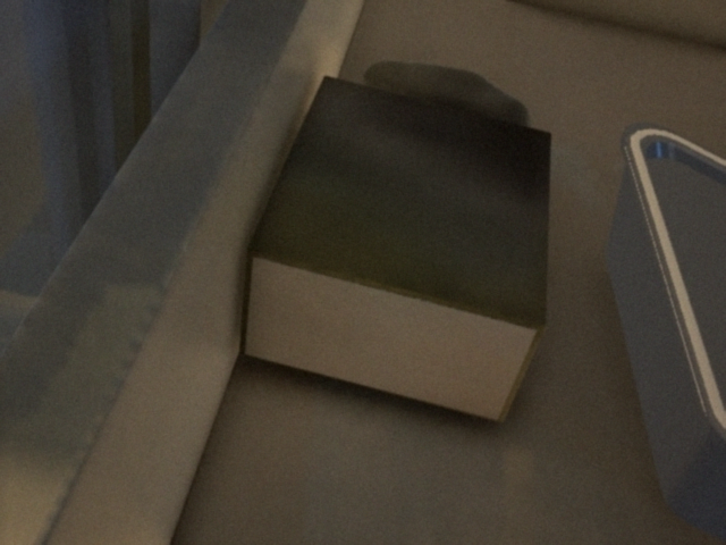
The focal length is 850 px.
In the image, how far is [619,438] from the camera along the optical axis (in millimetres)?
205

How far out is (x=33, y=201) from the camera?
167mm

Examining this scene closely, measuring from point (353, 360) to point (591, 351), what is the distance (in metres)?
0.07

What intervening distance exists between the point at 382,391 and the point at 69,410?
10.6cm

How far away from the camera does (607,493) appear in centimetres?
19.3

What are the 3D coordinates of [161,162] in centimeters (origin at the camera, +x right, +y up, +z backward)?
(-3.2, 1.8, -13.6)

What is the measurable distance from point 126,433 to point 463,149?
0.424 ft

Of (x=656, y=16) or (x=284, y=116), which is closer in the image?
(x=284, y=116)

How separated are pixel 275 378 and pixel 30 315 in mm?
97

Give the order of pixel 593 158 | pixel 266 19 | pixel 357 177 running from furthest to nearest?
pixel 593 158
pixel 357 177
pixel 266 19

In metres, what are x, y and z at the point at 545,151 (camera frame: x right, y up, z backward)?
(0.047, 0.032, -0.221)

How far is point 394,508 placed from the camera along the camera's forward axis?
0.18 metres

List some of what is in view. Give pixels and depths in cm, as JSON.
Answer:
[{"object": "small carton", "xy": [380, 237], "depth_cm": 18.4}]

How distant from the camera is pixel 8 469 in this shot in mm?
92

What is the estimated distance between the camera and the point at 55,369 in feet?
0.34

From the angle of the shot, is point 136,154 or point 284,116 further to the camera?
point 284,116

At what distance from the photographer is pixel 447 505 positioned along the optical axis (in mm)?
184

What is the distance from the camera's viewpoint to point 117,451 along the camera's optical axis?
4.28 inches
